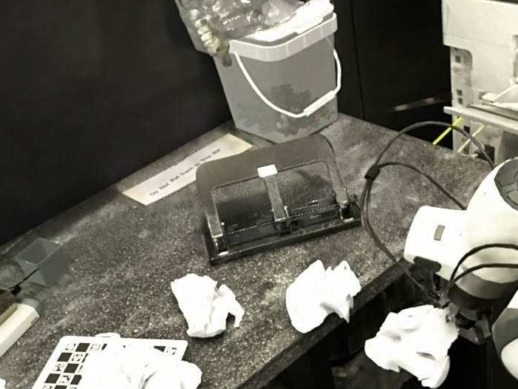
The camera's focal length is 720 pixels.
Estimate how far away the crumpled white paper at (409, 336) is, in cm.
93.0
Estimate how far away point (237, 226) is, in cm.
119.3
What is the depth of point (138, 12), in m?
1.373
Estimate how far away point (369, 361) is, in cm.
126.5
